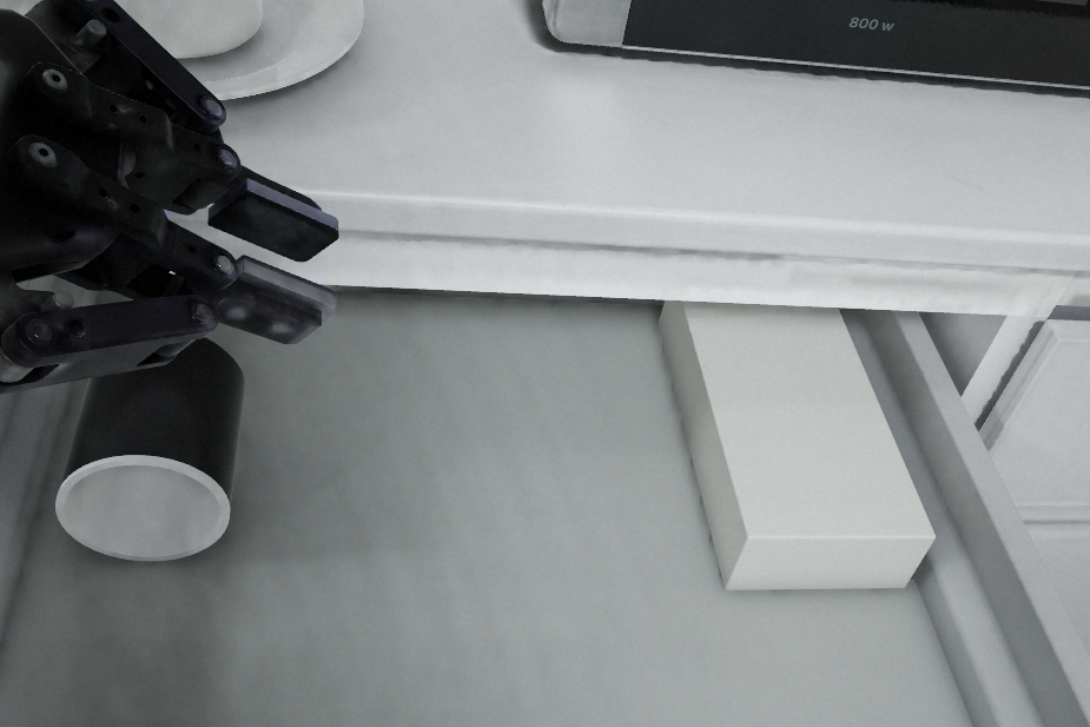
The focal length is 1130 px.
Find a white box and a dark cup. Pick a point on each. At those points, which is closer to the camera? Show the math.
White box: pixel (744, 388), depth ≈ 67.0 cm
Dark cup: pixel (169, 451), depth ≈ 52.9 cm
Compare the depths: 52.9 < 67.0
Closer to the camera: dark cup
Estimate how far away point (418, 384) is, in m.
0.694
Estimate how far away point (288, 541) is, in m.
0.595
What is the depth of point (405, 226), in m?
0.521
